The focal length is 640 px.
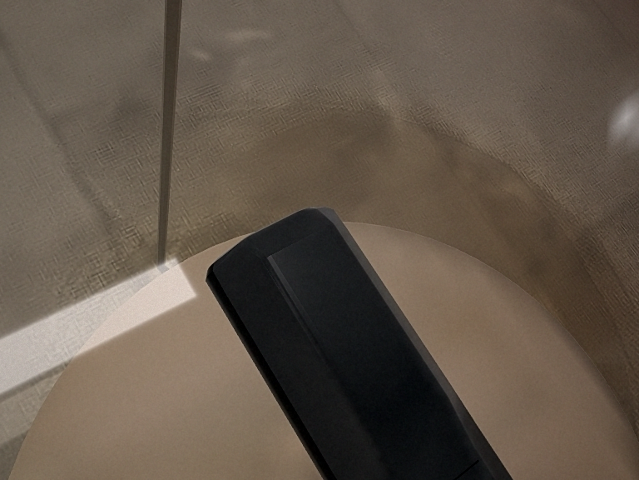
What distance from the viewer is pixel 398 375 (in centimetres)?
16.6

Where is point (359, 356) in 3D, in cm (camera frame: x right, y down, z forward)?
(1.0, 3.0, 16.5)

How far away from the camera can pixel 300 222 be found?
0.18 meters

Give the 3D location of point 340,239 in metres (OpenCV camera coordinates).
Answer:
(0.006, 0.000, 0.177)

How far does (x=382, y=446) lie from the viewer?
15.8 centimetres

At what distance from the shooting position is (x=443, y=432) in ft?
0.54

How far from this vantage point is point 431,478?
162mm

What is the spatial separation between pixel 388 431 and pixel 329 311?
34 millimetres

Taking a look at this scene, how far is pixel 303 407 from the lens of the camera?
0.17m

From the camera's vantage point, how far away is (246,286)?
6.80 inches

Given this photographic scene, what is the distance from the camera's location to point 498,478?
0.17m

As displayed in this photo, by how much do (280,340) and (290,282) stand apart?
0.052 feet

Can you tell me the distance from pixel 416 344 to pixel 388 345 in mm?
11

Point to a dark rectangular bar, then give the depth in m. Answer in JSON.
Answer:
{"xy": [383, 372], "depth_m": 0.165}

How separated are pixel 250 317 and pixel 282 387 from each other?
0.02 m
